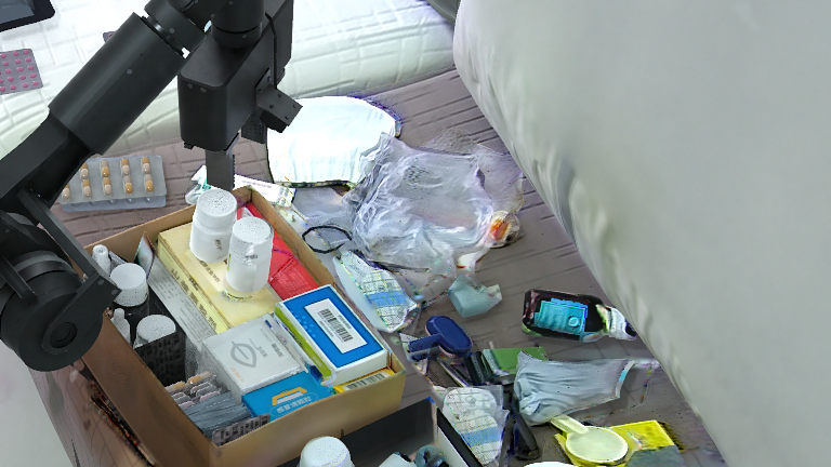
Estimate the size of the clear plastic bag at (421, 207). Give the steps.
True size ~ 13.8 cm
Endpoints: (350, 190), (489, 225)
Size in pixels = sqrt((489 - 350)**2 + (225 - 190)**2) = 143 px
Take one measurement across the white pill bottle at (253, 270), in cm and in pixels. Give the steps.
True size ~ 3.9 cm
Endpoints: (226, 267), (269, 273)
Size in pixels = sqrt((269 - 226)**2 + (273 - 267)**2) = 43 px
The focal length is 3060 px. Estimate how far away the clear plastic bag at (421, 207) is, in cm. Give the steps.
Distance = focal length * true size / size in pixels = 3060 * 13.8 / 143 = 295.3 cm
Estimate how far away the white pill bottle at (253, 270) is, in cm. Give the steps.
Distance = focal length * true size / size in pixels = 3060 * 3.9 / 43 = 277.5 cm
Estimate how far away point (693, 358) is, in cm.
265.5
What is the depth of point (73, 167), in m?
2.447
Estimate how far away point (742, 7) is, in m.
2.594
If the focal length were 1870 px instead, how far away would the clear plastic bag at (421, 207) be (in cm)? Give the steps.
Distance = focal length * true size / size in pixels = 1870 * 13.8 / 143 = 180.5 cm
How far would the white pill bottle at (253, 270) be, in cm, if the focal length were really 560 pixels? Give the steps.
Distance = focal length * true size / size in pixels = 560 * 3.9 / 43 = 50.8 cm
